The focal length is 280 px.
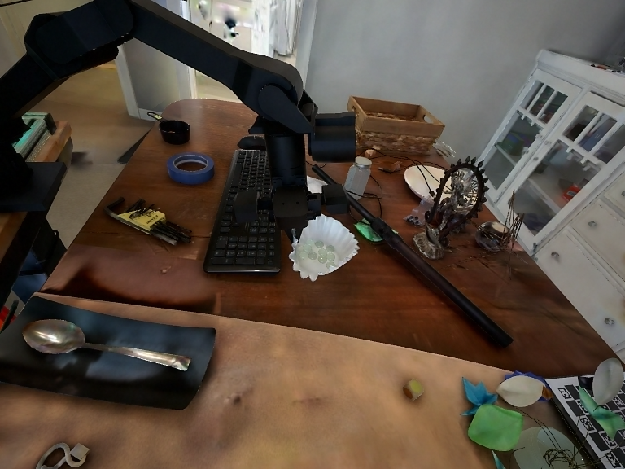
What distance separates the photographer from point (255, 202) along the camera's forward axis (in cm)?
44.2

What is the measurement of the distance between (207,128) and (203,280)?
61.0cm

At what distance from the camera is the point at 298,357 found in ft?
1.382

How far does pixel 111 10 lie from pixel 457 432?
2.185 feet

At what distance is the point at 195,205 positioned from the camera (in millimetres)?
634

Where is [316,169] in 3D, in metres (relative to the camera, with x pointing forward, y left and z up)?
(0.727, -0.012, 0.167)

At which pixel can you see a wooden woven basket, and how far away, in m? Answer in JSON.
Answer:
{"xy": [413, 135], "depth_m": 0.980}

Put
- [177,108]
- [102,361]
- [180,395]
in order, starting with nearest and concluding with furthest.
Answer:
[180,395]
[102,361]
[177,108]

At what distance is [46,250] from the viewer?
24.91 inches

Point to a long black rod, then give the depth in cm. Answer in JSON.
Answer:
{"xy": [458, 298], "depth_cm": 53.1}

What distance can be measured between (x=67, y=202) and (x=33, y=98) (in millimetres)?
1561

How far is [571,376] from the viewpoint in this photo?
1.484ft

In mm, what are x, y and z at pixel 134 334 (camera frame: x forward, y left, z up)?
(395, 250, -140)

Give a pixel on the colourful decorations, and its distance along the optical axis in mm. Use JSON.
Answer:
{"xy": [486, 429], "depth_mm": 373}

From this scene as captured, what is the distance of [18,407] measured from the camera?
32.4 cm

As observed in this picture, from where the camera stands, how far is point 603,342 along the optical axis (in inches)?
21.84

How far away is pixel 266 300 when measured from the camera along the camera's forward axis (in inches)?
19.32

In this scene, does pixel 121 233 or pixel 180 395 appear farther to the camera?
pixel 121 233

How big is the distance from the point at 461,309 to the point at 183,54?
0.611 meters

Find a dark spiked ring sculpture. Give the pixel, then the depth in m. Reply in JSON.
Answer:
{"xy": [428, 247], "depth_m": 0.644}

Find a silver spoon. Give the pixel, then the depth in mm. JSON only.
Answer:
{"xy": [59, 334], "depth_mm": 370}
